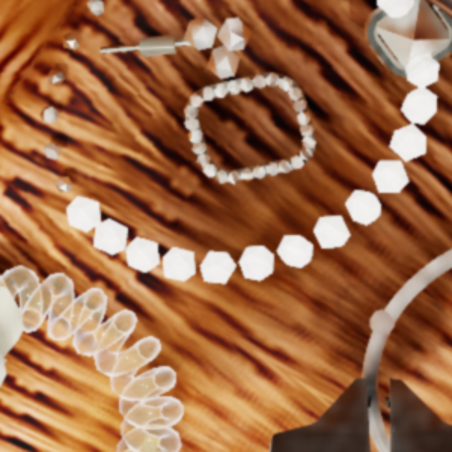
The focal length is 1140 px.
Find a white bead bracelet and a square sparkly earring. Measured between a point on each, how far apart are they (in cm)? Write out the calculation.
White bead bracelet: at (392, 23), depth ≈ 16.4 cm
Square sparkly earring: at (247, 86), depth ≈ 16.7 cm
Offset in the image plane ≈ 2.3 cm
Depth offset = 16.7 - 16.4 = 0.3 cm
Total distance = √(offset in the image plane² + depth offset²) = √(2.3² + 0.3²) = 2.3 cm
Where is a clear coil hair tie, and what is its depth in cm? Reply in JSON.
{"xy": [155, 433], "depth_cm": 19.2}
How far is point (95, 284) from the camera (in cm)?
18.5
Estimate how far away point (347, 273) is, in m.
0.184
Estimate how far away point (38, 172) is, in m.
0.178
